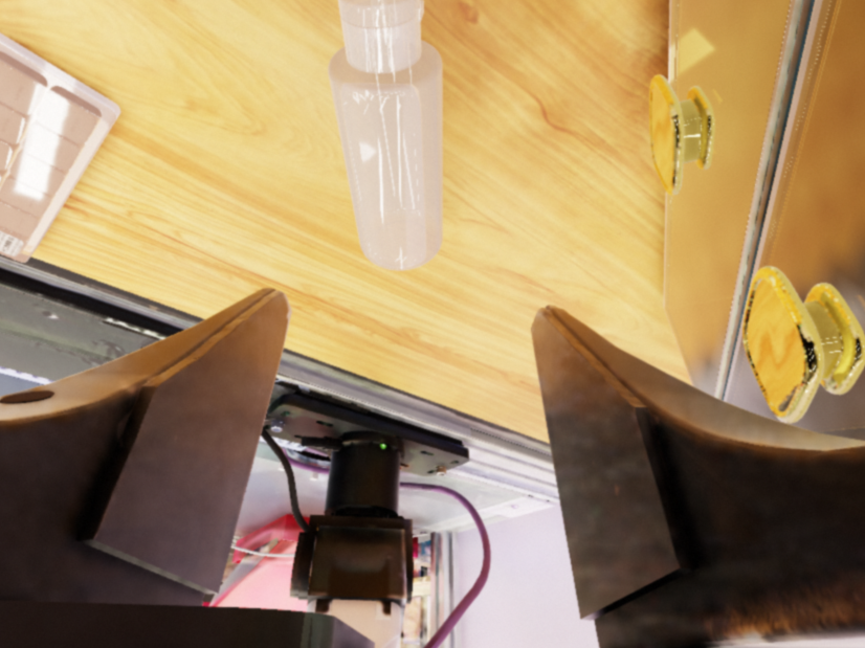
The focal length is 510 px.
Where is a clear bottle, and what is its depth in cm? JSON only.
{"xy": [371, 127], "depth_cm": 17.5}
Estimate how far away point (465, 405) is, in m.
0.43
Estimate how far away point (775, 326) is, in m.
0.11
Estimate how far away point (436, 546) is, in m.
0.75
